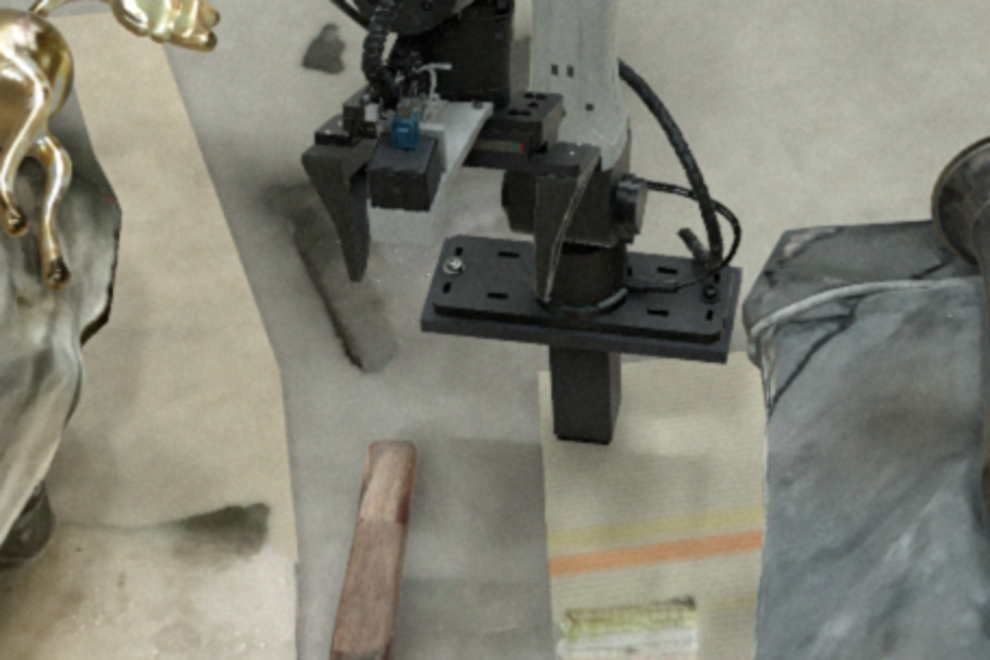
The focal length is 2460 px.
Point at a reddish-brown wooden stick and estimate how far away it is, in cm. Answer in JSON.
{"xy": [389, 461], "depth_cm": 171.9}
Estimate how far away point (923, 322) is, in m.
1.458
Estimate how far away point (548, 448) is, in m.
1.761
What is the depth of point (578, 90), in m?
1.514
